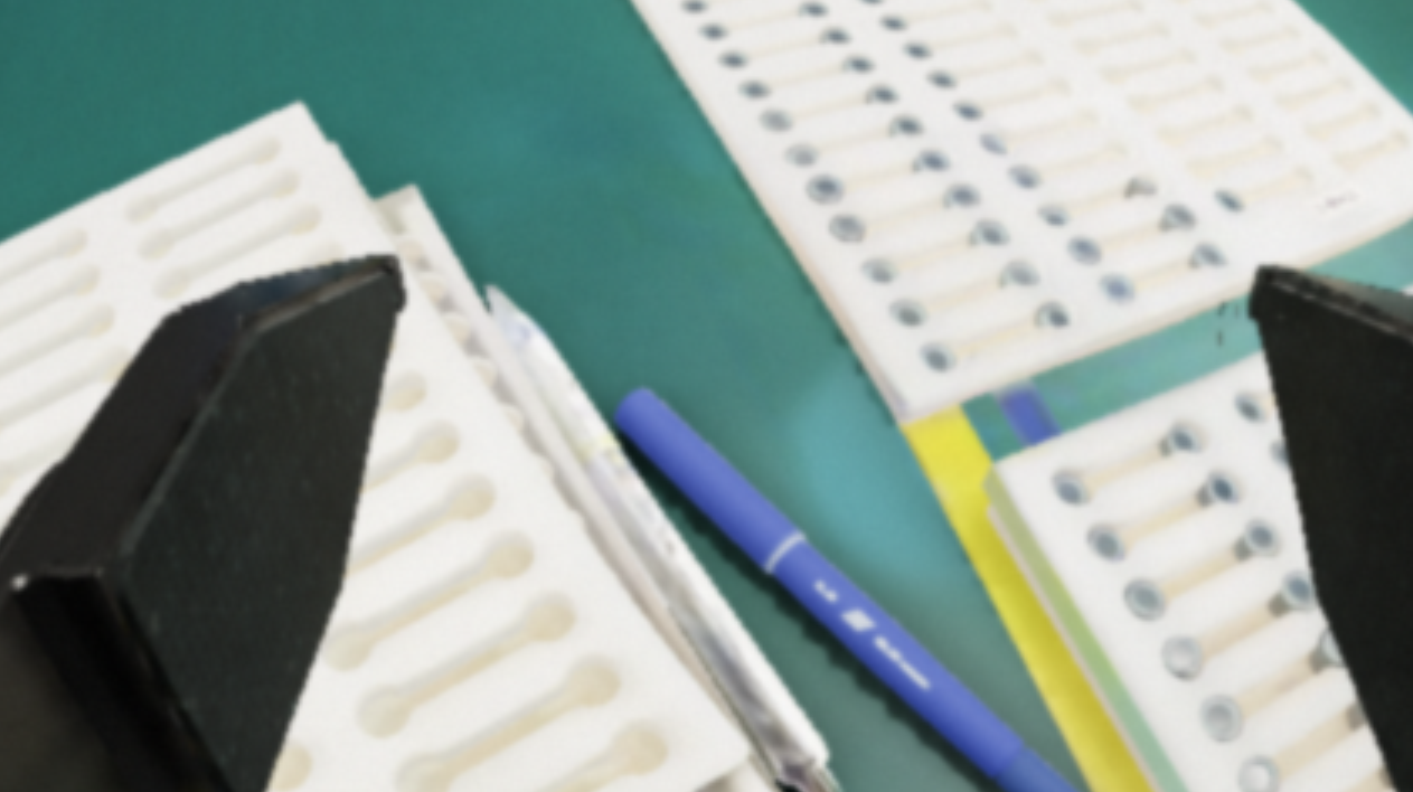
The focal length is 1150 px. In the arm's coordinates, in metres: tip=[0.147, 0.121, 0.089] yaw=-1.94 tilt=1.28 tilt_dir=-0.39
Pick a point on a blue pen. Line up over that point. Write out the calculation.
Blue pen: at (991, 756)
Going straight down, the gripper lands at: (746, 745)
Offset right in the image ≈ 0.049 m
Offset up in the image ≈ 0.000 m
Image right, in the arm's axes = (cos(yaw), sin(yaw)) = (cos(-1.94), sin(-1.94)) = (-0.361, -0.933)
Image up, in the arm's axes = (-sin(yaw), cos(yaw)) = (0.933, -0.361)
Move = offset right × image right + offset up × image up = 0.049 × (-0.361, -0.933) + 0.000 × (0.933, -0.361) = (-0.018, -0.046) m
Goal = tip + move = (0.147, 0.121) + (-0.018, -0.046) = (0.129, 0.075) m
Length of the move = √((-0.018)² + (-0.046)²) = 0.049 m
Lined up already (within 0.02 m)? 0.049 ≥ 0.02, so no
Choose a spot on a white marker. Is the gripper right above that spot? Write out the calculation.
White marker: at (706, 609)
Going straight down, the gripper lands at: (746, 745)
Offset right in the image ≈ -0.009 m
Offset up in the image ≈ 0.030 m
Image right, in the arm's axes = (cos(yaw), sin(yaw)) = (cos(-1.94), sin(-1.94)) = (-0.361, -0.933)
Image up, in the arm's axes = (-sin(yaw), cos(yaw)) = (0.933, -0.361)
Move = offset right × image right + offset up × image up = -0.009 × (-0.361, -0.933) + 0.030 × (0.933, -0.361) = (0.031, -0.002) m
Goal = tip + move = (0.147, 0.121) + (0.031, -0.002) = (0.178, 0.119) m
Length of the move = √(0.031² + (-0.002)²) = 0.031 m
Lined up (within 0.02 m)? 0.031 ≥ 0.02, so no
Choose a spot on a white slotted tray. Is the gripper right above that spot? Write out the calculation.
White slotted tray: at (1189, 68)
Going straight down, the gripper lands at: (746, 745)
Offset right in the image ≈ 0.147 m
Offset up in the image ≈ 0.232 m
Image right, in the arm's axes = (cos(yaw), sin(yaw)) = (cos(-1.94), sin(-1.94)) = (-0.361, -0.933)
Image up, in the arm's axes = (-sin(yaw), cos(yaw)) = (0.933, -0.361)
Move = offset right × image right + offset up × image up = 0.147 × (-0.361, -0.933) + 0.232 × (0.933, -0.361) = (0.163, -0.221) m
Goal = tip + move = (0.147, 0.121) + (0.163, -0.221) = (0.310, -0.100) m
Length of the move = √(0.163² + (-0.221)²) = 0.275 m
Lined up (within 0.02 m)? 0.275 ≥ 0.02, so no
